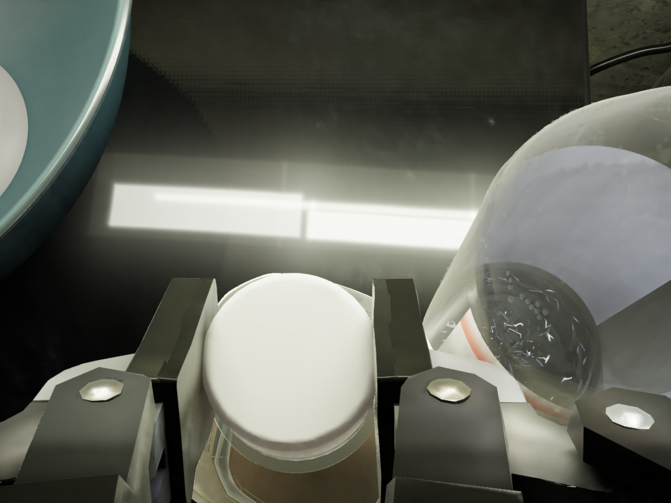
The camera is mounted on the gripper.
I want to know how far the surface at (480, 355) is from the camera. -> 22.0 centimeters
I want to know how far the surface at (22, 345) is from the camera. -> 36.4 centimeters
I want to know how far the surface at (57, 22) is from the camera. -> 38.6 centimeters
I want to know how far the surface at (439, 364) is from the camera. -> 10.4 centimeters
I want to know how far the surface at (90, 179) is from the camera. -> 39.0 centimeters
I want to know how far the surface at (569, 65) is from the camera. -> 40.9 centimeters
